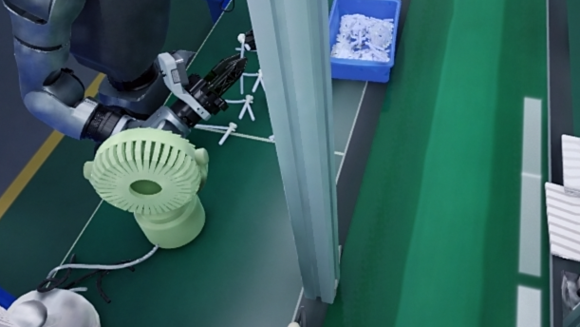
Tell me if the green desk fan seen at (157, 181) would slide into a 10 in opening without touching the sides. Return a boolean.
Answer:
True
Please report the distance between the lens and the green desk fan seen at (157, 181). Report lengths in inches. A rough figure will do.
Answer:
25 in.
